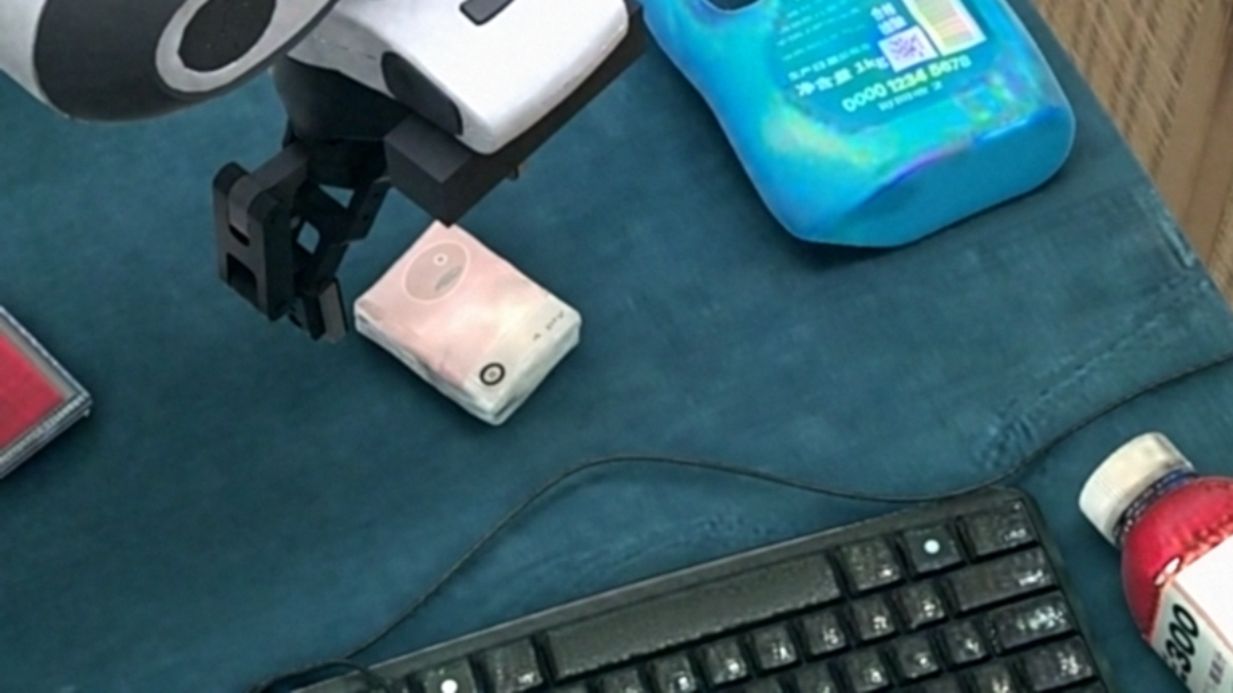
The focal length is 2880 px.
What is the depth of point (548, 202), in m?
1.19
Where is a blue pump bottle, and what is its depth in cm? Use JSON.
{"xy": [848, 147], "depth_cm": 113.2}
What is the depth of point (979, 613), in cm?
105.5
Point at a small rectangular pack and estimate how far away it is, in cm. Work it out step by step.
Location: (506, 351)
Opposite edges: (392, 266), (543, 377)
Apparent size = √((543 - 392)² + (377 - 266)²) = 187 px
Real size ≈ 7.5 cm
Depth = focal length · real size / apparent size = 2880 · 7.5 / 187 = 115.5 cm
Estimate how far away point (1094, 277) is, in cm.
116.3
